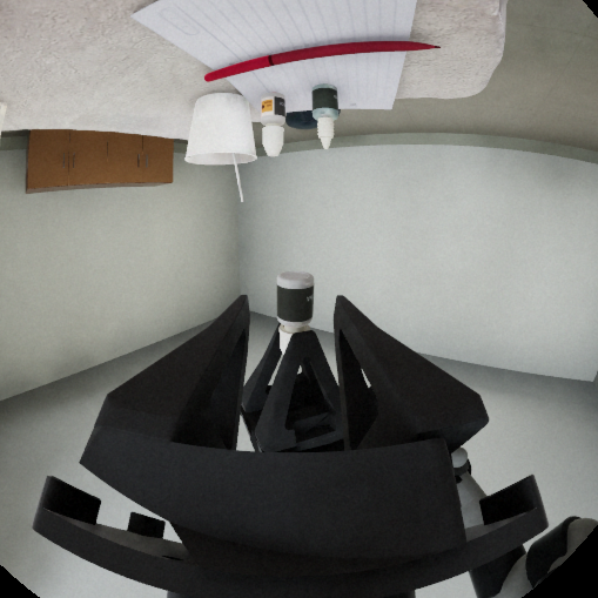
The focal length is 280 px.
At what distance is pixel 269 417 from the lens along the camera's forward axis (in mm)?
162

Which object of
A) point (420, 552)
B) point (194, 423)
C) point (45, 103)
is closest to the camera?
point (420, 552)

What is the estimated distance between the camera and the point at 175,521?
0.034 m

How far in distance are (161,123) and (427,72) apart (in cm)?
28.6

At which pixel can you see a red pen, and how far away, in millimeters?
(302, 54), 124 millimeters

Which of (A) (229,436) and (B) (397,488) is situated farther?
(A) (229,436)

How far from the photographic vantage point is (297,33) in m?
0.107

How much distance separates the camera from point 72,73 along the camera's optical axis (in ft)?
0.323

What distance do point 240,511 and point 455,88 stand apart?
268mm

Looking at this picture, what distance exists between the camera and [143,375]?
2.21 inches

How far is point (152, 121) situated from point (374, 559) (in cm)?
36.6

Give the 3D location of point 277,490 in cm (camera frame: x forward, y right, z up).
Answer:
(3.9, -0.3, -3.2)

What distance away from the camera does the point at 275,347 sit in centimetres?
18.5

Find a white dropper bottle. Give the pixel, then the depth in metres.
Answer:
(271, 111), 0.198 metres

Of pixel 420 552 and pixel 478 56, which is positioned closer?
pixel 420 552

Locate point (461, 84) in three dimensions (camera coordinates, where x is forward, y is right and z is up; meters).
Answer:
(0.142, 0.128, 0.158)

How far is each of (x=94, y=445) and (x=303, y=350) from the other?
13.4 cm

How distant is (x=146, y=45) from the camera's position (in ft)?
0.322

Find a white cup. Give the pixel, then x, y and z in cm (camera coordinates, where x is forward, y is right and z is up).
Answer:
[207,136], at (19.8, -7.6, 13.5)

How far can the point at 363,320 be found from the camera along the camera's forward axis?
0.300ft
